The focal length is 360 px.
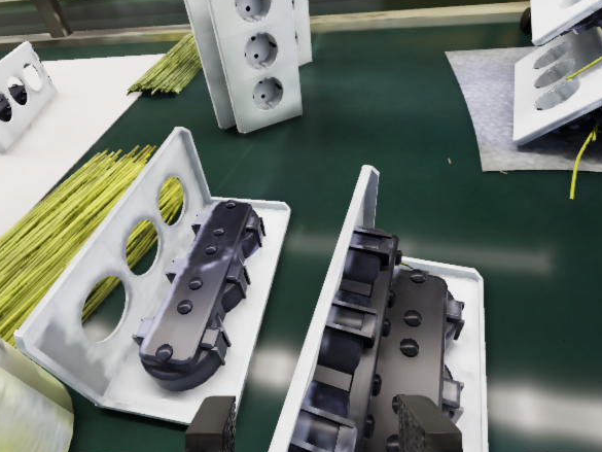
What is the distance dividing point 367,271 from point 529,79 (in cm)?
35.9

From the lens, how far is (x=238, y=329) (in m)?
0.246

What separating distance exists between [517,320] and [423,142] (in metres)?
0.203

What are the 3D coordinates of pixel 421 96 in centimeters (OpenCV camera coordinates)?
(15.0, -16.4, 44.5)

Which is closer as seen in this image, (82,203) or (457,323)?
(457,323)

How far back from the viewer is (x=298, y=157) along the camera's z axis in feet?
1.247

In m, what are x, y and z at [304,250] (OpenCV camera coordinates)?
(0.002, 0.019, 0.292)

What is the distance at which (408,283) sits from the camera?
230 mm

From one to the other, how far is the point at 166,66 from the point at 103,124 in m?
0.156

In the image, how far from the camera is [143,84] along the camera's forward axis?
1.670ft

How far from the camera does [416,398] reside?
9.3 cm

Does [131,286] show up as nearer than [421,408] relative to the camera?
No

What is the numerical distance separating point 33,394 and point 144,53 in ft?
2.170

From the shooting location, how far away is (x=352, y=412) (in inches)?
6.00

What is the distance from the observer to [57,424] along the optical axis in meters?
0.198

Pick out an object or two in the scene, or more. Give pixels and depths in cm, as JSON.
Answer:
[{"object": "socket assembly", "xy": [176, 344], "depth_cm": 21.4}, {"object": "yellow wires", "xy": [171, 71], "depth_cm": 53.7}]

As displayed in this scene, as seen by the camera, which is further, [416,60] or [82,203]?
[416,60]

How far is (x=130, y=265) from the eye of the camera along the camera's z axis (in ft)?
0.961
